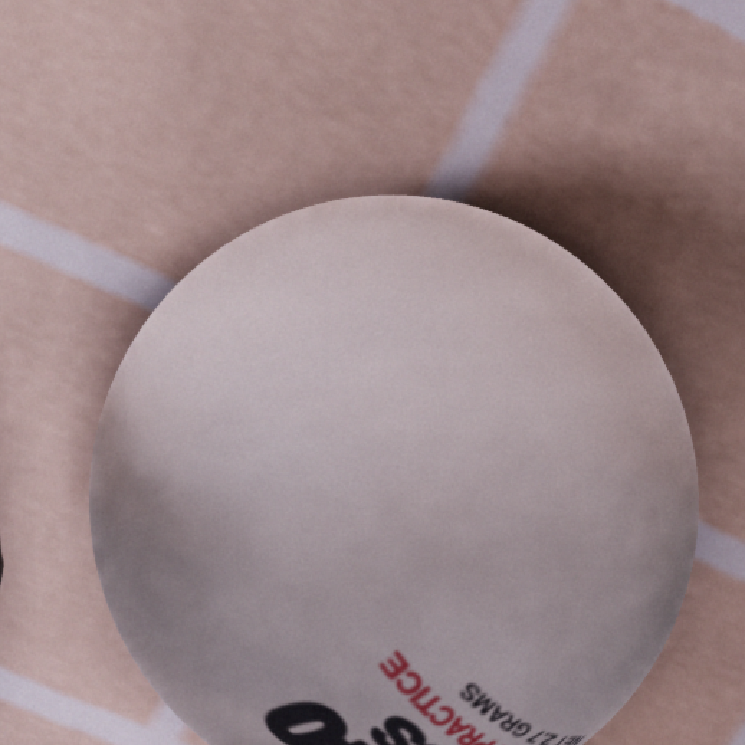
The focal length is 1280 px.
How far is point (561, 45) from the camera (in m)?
0.10
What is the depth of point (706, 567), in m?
0.11
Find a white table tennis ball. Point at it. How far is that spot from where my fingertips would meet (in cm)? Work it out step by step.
Where the fingertips would meet: at (418, 444), depth ~ 9.1 cm
White table tennis ball: at (355, 456), depth ~ 6.8 cm
Ahead = object depth - fingertip depth = 6.8 - 9.1 = -2.3 cm
Right of the fingertips ~ -0.5 cm
Down from the fingertips ~ -0.1 cm
Straight-line distance = sqrt(ahead**2 + right**2 + down**2) = sqrt((-2.3)**2 + (-0.5)**2 + (-0.1)**2) = 2.4 cm
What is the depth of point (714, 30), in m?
0.10
